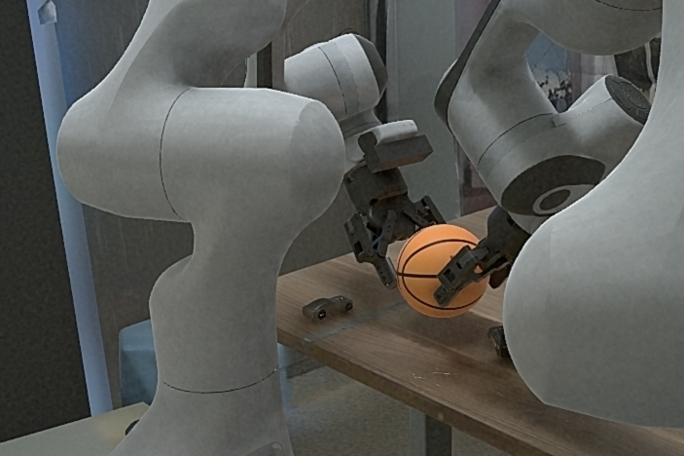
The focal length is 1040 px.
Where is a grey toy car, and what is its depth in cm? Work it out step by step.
Position in the image: (337, 303)
Edge pixels: (302, 314), (351, 299)
Span in the image = √((351 - 302)² + (314 - 299)²) = 51 px
Actual span ≈ 7.5 cm
Depth = focal length · actual span / span in the image = 1040 · 7.5 / 51 = 152.9 cm
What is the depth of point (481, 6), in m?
1.847
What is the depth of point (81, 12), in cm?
253.8
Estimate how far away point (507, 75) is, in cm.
102.6
